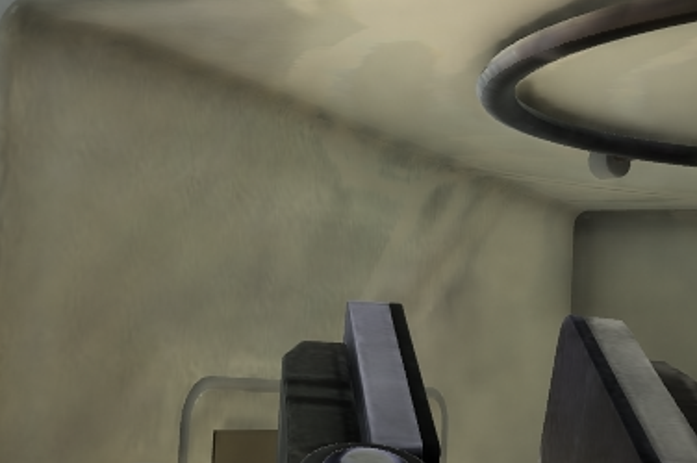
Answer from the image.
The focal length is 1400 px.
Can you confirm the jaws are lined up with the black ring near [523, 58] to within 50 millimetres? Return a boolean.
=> True
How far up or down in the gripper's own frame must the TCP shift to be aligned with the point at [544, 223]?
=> Move 0.071 metres down.
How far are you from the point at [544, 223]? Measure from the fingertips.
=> Something like 0.270 metres.
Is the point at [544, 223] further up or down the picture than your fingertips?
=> The point at [544, 223] is further up in the picture.
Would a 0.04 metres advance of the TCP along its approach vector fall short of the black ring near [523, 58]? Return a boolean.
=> True
